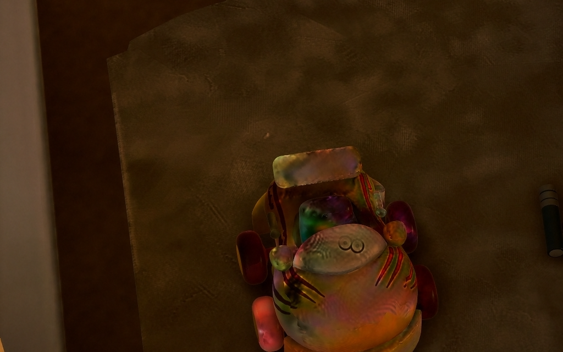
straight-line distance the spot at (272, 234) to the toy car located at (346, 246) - 0.052 m
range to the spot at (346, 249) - 0.968 m
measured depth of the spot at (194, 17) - 1.148 m
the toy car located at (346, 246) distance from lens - 0.968 m
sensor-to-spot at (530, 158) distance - 1.079 m
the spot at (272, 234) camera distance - 1.002 m
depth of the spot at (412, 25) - 1.139 m
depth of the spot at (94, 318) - 1.694 m
